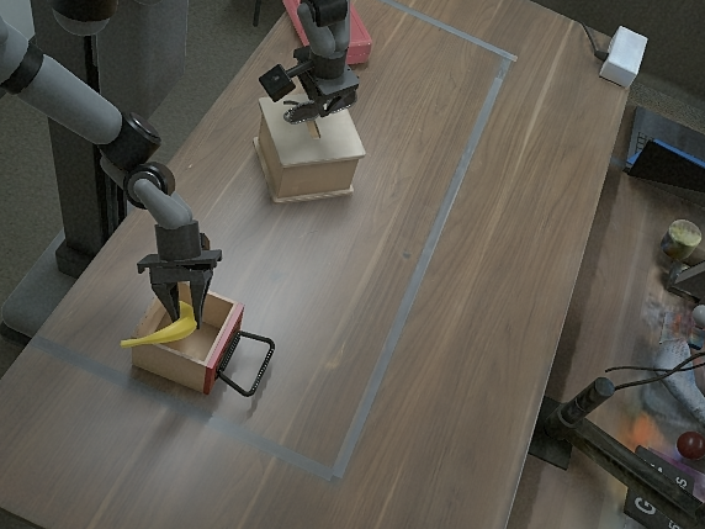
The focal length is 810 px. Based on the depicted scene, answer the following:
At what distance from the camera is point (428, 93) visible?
1636 mm

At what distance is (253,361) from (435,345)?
0.30m

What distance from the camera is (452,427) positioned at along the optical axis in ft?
4.06

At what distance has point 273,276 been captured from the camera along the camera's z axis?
4.330ft

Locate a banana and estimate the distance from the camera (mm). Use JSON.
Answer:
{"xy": [189, 322], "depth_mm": 1074}

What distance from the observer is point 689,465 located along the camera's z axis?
56.72 inches

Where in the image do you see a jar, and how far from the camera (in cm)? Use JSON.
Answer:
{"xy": [679, 232], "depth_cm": 168.4}

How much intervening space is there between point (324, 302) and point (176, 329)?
31.8cm

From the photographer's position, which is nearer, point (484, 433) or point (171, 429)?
point (171, 429)

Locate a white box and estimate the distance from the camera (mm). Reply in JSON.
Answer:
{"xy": [624, 51], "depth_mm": 1770}

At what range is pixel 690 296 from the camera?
5.388 ft

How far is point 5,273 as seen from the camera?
2.18m

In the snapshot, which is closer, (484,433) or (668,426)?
(484,433)

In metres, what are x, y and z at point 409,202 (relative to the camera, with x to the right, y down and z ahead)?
(0.105, -0.112, 1.466)

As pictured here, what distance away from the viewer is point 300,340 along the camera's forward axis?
4.152 ft

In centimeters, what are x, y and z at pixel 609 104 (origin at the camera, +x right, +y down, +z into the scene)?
(55.7, -34.7, 173.6)

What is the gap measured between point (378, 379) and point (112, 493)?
1.381 feet

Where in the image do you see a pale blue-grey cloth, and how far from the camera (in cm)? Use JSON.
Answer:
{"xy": [703, 414], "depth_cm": 148.0}

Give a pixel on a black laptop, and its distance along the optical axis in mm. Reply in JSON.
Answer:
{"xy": [657, 137], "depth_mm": 1884}

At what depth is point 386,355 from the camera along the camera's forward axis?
4.208 ft

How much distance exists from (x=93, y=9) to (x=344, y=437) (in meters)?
0.70

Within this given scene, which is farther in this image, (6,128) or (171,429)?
(6,128)
